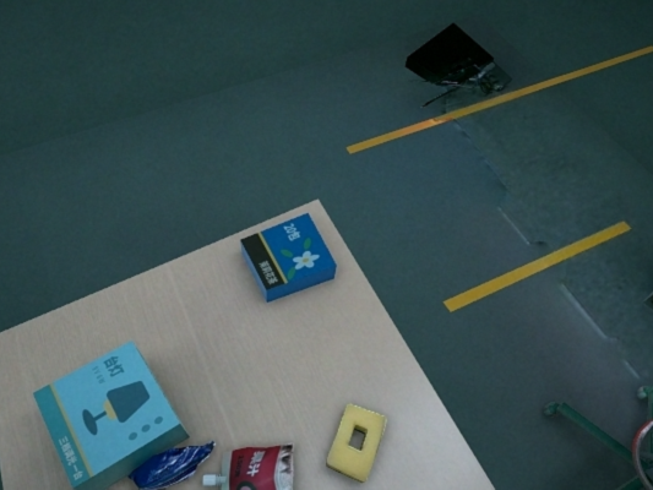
which one is more distant the dark blue snack packet at 172,463 or the point at 255,303
A. the dark blue snack packet at 172,463
B. the point at 255,303
B
Give the depth of the point at 301,418 relative to the camera.
A. 59.5 inches
B. 32.2 inches
B
Estimate the distance between the camera and the blue box at 292,256.
A. 57.1 inches
B. 36.1 inches
B
Depth ordering question: the point at 208,335 in front of the teal box at 101,409 relative to the camera?
A. Yes
B. No
B
Check whether the distance from the camera to the yellow sponge block at 353,414 is below 70 inches.
A. No
B. Yes
B
What's nearer the camera in this picture, the point at 158,301 or the point at 406,472?
A. the point at 406,472
B. the point at 158,301
A
